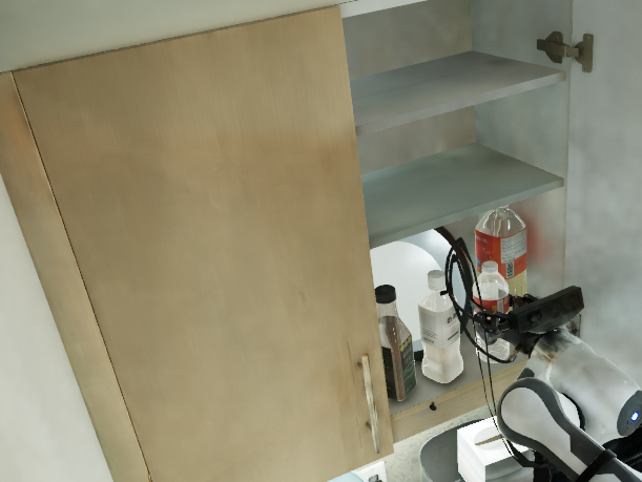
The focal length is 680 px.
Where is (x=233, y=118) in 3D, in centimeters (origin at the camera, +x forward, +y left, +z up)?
(87.0, 11.2, 15.8)

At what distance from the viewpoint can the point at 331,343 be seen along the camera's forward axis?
1.064 metres

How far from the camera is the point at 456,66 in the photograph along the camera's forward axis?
1.208 metres

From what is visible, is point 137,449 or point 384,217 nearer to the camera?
point 137,449

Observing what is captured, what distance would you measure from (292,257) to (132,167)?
0.263 m

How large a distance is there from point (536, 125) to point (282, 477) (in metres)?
0.747

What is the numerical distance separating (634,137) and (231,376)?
27.56 inches

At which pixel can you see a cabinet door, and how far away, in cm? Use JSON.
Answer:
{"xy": [232, 299], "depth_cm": 96.6}

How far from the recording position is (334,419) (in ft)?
3.687

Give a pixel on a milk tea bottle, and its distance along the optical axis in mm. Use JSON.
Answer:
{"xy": [447, 367], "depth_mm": 1239}

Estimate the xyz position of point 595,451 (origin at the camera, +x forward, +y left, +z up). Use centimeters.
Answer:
(90.4, -36.7, -28.1)

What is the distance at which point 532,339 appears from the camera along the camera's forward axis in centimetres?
111.8

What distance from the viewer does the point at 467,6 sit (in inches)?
49.97

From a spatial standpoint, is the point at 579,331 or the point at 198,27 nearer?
the point at 198,27

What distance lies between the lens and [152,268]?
902mm

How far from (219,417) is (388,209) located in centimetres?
43.7

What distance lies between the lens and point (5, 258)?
0.635 meters

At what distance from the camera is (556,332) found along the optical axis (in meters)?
1.098

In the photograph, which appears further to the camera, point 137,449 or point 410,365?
point 410,365
